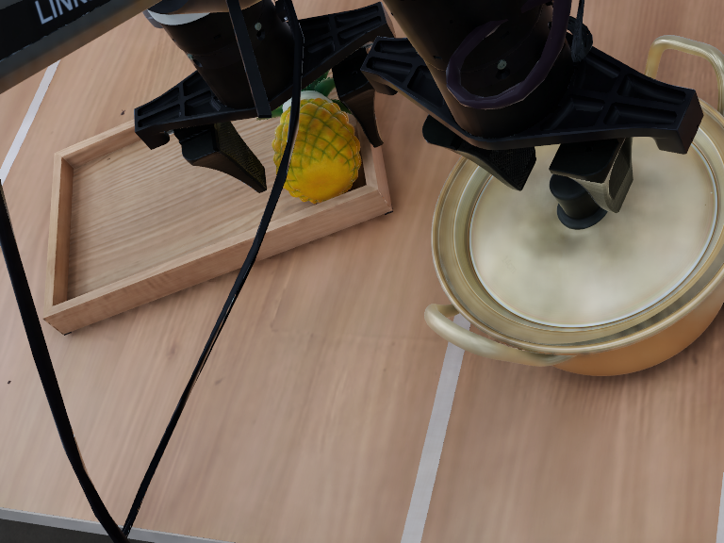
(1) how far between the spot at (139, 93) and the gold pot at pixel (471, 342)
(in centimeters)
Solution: Going straight from the spot at (139, 93) to the gold pot at pixel (471, 342) covers 47.3cm.
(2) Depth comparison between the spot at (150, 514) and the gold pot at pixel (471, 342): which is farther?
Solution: Between the gold pot at pixel (471, 342) and the spot at (150, 514), the one that lies farther from the camera is the spot at (150, 514).
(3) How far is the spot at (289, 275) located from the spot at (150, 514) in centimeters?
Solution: distance from the spot at (289, 275) to the spot at (150, 514) is roughly 17.6cm
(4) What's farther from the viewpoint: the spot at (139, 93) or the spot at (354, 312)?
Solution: Comparing the spot at (354, 312) and the spot at (139, 93), the more distant object is the spot at (139, 93).
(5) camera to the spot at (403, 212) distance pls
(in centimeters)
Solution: Measured from the camera, the spot at (403, 212) is 72.6cm away.
